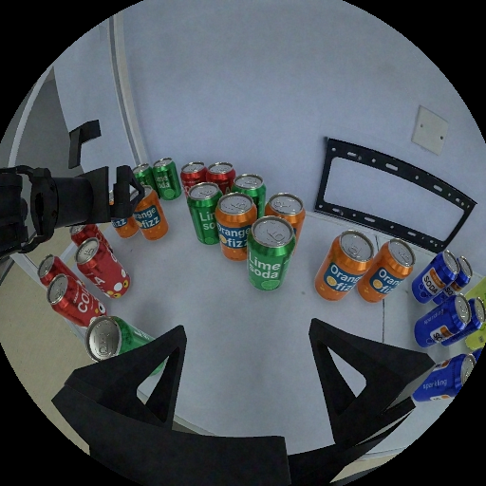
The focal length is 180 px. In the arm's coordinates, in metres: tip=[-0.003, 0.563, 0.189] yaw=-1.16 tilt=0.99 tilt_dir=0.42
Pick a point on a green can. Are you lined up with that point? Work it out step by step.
Green can: at (274, 233)
Where the gripper would land if lowered straight down: (248, 357)
Error right in the picture ≈ 0.039 m
Error up in the picture ≈ 0.132 m
Picture right, in the arm's axes = (cos(yaw), sin(yaw)) = (cos(-1.16), sin(-1.16)) = (0.399, -0.917)
Picture up, in the arm's axes = (-sin(yaw), cos(yaw)) = (0.917, 0.399)
Move = error right · picture right + error up · picture up = 0.039 · (0.399, -0.917) + 0.132 · (0.917, 0.399) = (0.137, 0.017) m
Goal = tip + move = (-0.003, 0.563) + (0.137, 0.017) = (0.134, 0.580) m
Length of the move = √(0.137² + 0.017²) = 0.138 m
Lined up (within 0.02 m)? 0.138 ≥ 0.02, so no
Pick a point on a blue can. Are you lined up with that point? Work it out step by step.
Blue can: at (429, 326)
Where the gripper would land if lowered straight down: (248, 357)
Error right in the picture ≈ 0.307 m
Error up in the picture ≈ -0.030 m, ignoring height (the point only appears above the landing spot because of the viewpoint)
Picture right, in the arm's axes = (cos(yaw), sin(yaw)) = (cos(-1.16), sin(-1.16)) = (0.399, -0.917)
Picture up, in the arm's axes = (-sin(yaw), cos(yaw)) = (0.917, 0.399)
Move = error right · picture right + error up · picture up = 0.307 · (0.399, -0.917) + (-0.030) · (0.917, 0.399) = (0.095, -0.293) m
Goal = tip + move = (-0.003, 0.563) + (0.095, -0.293) = (0.092, 0.270) m
Length of the move = √(0.095² + (-0.293)²) = 0.308 m
Lined up (within 0.02 m)? 0.308 ≥ 0.02, so no
